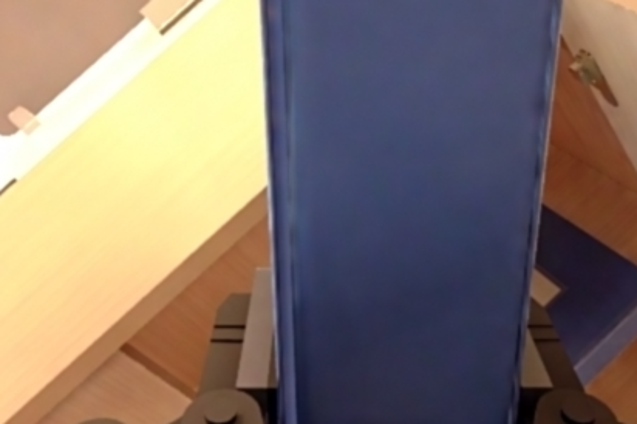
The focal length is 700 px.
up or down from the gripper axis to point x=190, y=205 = down
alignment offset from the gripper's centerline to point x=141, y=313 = 142 mm left; 223 mm down
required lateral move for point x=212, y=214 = left
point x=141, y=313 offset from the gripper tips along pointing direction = 293 mm
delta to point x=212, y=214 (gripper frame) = 94 mm left; 166 mm down; 336 mm forward
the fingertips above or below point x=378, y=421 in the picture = above
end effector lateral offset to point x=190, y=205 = 115 mm left
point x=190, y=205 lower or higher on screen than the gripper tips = higher
